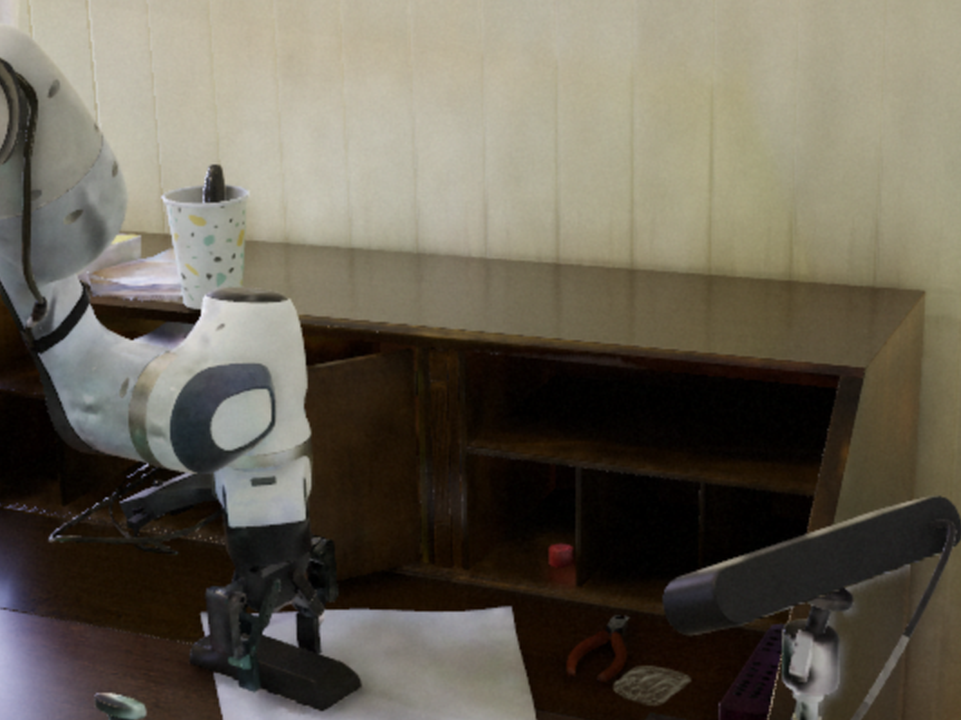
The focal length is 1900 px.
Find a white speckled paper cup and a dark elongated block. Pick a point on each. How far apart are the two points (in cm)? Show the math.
White speckled paper cup: at (199, 243), depth ≈ 188.0 cm
Dark elongated block: at (323, 682), depth ≈ 162.8 cm
Difference across the image ≈ 41.7 cm
Depth difference = 188.0 - 162.8 = 25.2 cm
Total distance = √(difference across the image² + depth difference²) = √(41.7² + 25.2²) = 48.7 cm
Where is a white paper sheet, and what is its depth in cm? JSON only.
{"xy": [404, 699], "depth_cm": 163.7}
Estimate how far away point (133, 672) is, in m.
1.722
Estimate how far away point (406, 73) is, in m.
2.061
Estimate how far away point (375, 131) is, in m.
2.100
